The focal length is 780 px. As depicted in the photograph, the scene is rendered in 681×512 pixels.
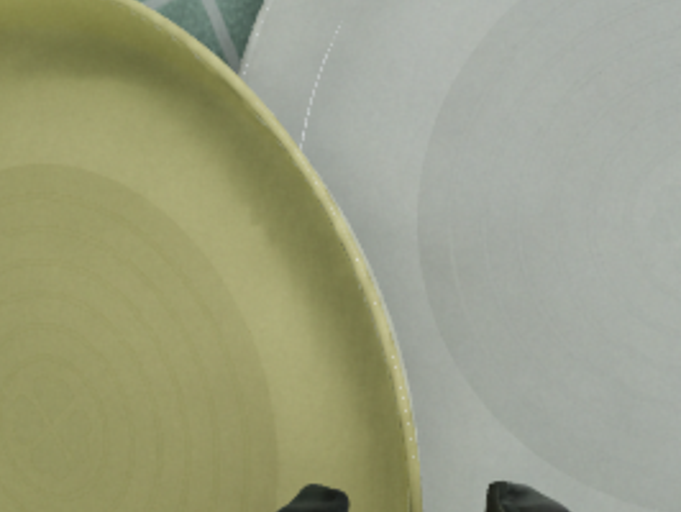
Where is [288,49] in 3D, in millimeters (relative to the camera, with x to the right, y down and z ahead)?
(-10, -41, 155)

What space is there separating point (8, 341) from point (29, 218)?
0.092 feet

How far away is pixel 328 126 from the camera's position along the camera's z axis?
16.4 cm

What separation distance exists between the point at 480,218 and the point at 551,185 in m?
0.015

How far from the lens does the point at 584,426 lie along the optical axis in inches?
5.92

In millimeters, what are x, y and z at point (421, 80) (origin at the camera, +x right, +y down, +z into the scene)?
(17, -35, 158)

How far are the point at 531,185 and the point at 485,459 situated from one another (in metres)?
0.056

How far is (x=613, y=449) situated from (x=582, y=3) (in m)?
0.086

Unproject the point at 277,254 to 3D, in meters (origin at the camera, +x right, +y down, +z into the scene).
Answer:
(-0.011, 0.000, 0.143)

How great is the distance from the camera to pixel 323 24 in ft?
0.521

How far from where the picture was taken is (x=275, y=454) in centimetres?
14.7

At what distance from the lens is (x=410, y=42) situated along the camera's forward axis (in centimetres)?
15.8

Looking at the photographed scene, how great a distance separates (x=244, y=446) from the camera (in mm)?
150

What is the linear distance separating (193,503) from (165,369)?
0.088 feet

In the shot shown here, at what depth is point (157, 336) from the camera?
15.7 centimetres

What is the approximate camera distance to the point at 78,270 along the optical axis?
0.540 feet

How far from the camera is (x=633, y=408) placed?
5.81 inches
